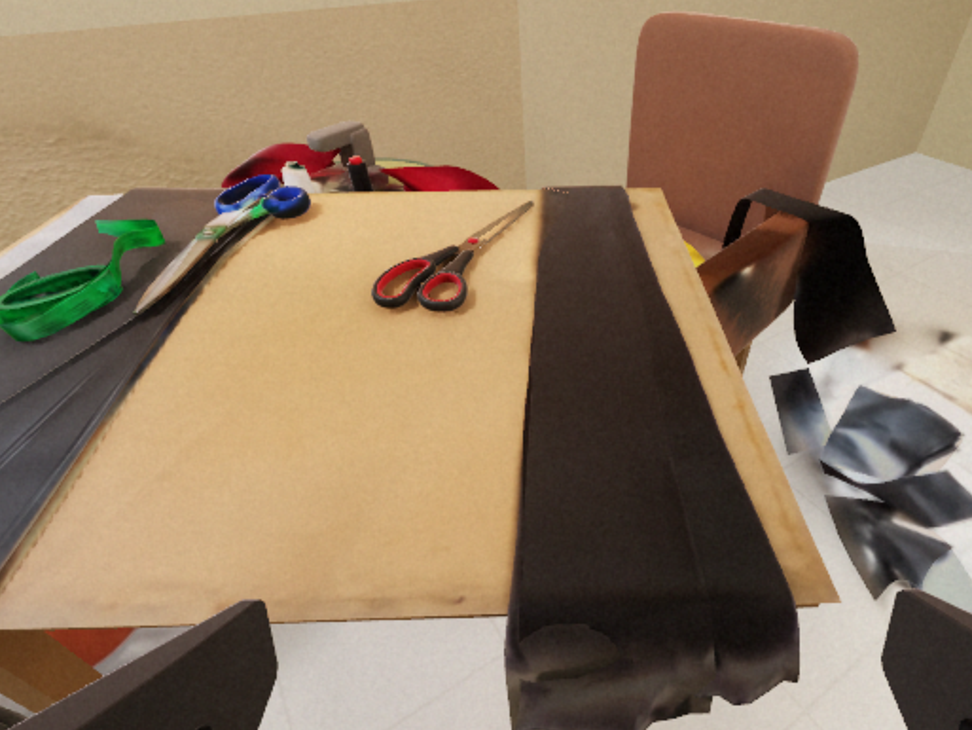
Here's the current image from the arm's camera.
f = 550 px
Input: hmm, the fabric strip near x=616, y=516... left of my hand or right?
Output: right
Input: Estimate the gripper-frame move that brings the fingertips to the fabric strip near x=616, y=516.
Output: right by 0.030 m, down by 0.118 m and forward by 0.193 m
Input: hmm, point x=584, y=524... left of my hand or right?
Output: right
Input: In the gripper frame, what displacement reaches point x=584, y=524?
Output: right by 0.012 m, down by 0.120 m and forward by 0.189 m
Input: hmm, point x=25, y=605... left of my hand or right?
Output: left
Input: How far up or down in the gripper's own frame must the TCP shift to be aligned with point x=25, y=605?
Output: down by 0.140 m
